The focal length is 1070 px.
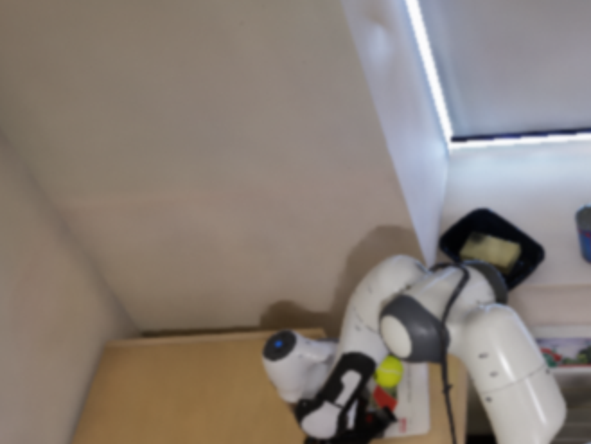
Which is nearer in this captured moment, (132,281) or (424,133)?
(424,133)

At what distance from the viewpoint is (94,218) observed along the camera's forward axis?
238.3 centimetres

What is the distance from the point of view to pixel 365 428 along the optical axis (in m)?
2.212

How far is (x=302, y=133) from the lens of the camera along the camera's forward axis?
204.6cm

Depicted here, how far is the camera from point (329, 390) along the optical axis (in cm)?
181.3

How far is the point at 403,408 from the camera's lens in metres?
2.238

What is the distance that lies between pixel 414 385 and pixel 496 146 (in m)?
0.638

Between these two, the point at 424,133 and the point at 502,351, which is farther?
the point at 424,133

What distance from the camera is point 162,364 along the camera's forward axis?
2.468 m

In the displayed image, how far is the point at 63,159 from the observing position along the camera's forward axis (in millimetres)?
2244

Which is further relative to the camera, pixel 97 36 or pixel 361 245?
pixel 361 245

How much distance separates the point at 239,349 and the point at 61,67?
76.6cm

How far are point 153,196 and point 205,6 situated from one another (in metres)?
0.558

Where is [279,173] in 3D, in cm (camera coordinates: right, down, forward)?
(-3.2, -9.7, 214.8)

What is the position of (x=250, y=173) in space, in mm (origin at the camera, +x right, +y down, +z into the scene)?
(-90, -98, 2165)

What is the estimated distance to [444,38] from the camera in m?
2.308

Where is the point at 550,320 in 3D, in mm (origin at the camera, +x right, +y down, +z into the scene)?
(567, 220, 2355)

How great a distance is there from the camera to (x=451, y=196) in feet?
8.132

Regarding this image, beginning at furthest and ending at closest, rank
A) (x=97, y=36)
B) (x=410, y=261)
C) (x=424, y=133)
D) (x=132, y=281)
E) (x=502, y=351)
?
(x=132, y=281)
(x=424, y=133)
(x=97, y=36)
(x=410, y=261)
(x=502, y=351)

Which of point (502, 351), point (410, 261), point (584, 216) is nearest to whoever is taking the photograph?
point (502, 351)

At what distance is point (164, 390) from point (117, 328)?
0.267 m

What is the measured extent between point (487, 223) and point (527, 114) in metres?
0.276

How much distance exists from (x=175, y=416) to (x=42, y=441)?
283 mm
